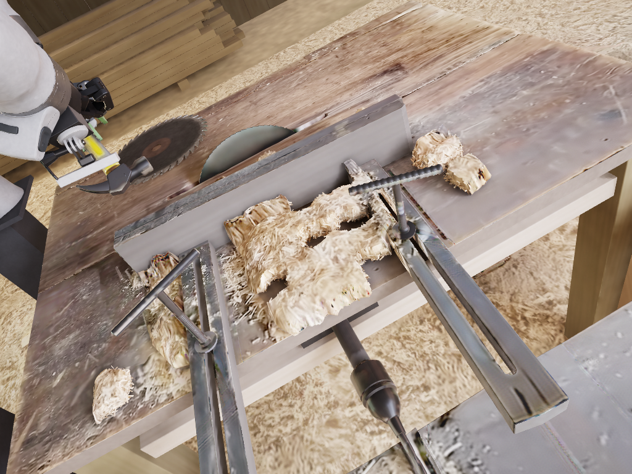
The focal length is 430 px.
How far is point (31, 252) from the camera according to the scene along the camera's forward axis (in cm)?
112.5

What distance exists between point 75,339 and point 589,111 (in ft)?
2.838

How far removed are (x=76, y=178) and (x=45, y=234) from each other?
782mm

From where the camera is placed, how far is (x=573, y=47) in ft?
2.527

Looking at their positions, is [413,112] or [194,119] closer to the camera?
[413,112]

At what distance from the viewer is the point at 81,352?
0.653m

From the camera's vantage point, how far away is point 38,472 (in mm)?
532

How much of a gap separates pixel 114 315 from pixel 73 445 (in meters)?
0.201

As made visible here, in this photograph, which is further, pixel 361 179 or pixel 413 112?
pixel 413 112

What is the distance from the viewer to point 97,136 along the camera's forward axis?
0.799 meters

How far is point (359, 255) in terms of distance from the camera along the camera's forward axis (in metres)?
0.572

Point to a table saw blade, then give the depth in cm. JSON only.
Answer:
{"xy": [231, 145], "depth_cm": 85.9}

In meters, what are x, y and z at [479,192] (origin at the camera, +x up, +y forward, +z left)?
(0.063, 0.607, -0.232)

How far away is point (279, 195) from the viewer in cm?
68.1

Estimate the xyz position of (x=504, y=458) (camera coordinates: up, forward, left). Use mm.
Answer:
(-246, 476, -209)

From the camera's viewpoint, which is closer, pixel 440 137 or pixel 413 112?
pixel 440 137

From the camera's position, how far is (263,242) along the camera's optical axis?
637 millimetres

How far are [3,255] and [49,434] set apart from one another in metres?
0.735
